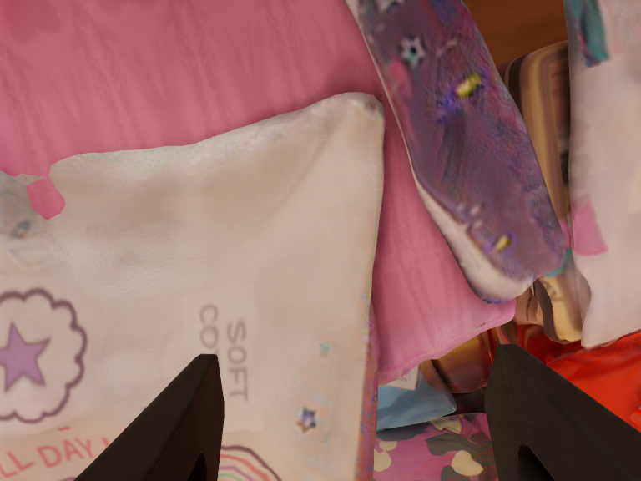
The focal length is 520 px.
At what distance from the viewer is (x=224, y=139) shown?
6.88 inches

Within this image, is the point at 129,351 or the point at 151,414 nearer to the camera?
the point at 151,414

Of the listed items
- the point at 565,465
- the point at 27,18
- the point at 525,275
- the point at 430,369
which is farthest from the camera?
the point at 430,369

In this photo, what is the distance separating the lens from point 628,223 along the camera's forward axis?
24.4cm

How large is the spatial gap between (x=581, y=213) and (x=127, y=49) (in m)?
0.211

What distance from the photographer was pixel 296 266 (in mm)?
178

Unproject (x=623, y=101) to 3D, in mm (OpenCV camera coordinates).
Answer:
(134, -62, 230)

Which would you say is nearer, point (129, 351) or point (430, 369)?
point (129, 351)

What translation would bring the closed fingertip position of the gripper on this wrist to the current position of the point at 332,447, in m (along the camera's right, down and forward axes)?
(-0.001, 0.050, 0.095)

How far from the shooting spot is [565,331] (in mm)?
284

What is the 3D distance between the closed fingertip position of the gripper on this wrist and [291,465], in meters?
0.105

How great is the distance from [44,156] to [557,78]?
0.770 ft

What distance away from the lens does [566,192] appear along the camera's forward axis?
0.886 feet

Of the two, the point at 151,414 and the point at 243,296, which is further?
the point at 243,296

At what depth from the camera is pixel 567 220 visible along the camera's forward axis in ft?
0.892

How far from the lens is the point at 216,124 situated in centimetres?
17.6

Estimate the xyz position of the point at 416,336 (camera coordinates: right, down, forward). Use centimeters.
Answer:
(3.7, 3.7, 19.8)

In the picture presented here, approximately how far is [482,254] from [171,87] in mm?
122

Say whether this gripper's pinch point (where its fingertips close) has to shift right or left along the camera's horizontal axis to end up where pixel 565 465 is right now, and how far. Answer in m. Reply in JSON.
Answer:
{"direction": "right", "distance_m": 0.023}

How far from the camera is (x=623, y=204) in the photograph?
9.47 inches

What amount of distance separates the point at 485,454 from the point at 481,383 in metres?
0.054

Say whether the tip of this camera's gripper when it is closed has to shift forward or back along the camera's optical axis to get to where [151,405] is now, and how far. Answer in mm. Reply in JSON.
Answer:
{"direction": "back", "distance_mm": 20}

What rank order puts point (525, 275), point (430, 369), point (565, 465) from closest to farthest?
point (565, 465) → point (525, 275) → point (430, 369)

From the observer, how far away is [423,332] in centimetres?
19.8

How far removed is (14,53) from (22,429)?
0.122 meters

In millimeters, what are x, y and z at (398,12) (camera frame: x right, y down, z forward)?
(26, -76, 173)
